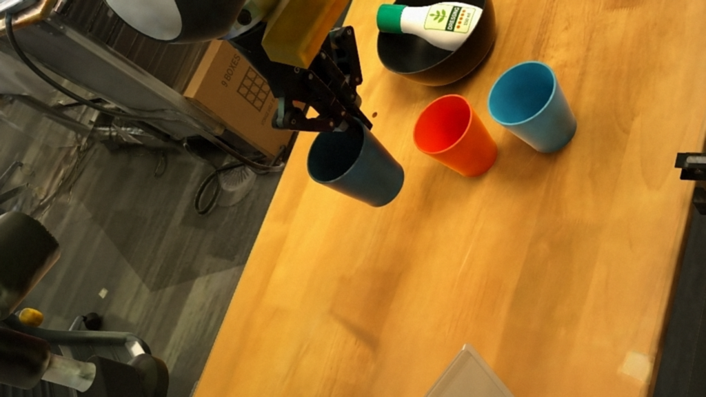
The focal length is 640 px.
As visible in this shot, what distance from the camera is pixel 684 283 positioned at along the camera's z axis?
1284mm

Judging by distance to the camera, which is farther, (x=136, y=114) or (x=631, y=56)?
(x=136, y=114)

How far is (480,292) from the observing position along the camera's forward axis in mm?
704

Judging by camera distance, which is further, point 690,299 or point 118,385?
point 690,299

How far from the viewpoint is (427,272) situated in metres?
0.76

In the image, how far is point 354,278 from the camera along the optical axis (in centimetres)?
83.0

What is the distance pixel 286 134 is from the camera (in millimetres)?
2292

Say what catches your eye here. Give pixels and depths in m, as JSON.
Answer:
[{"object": "orange cup", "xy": [465, 139], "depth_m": 0.705}, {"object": "light blue cup", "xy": [515, 98], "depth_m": 0.723}, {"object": "dark blue cup", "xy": [361, 175], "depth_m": 0.635}]

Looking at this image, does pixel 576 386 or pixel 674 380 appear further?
pixel 674 380

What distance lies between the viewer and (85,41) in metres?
1.83

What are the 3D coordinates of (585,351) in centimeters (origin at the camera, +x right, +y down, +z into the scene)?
(22.0, 14.5, 60.6)

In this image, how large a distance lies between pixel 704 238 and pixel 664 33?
754 millimetres

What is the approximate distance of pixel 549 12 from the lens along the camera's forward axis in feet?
2.66

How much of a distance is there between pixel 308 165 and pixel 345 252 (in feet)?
0.73

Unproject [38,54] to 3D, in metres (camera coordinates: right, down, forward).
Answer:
(-1.027, -0.469, 2.093)

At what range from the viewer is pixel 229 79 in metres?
2.11

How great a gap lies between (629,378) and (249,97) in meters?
1.78

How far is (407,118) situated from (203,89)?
1.29m
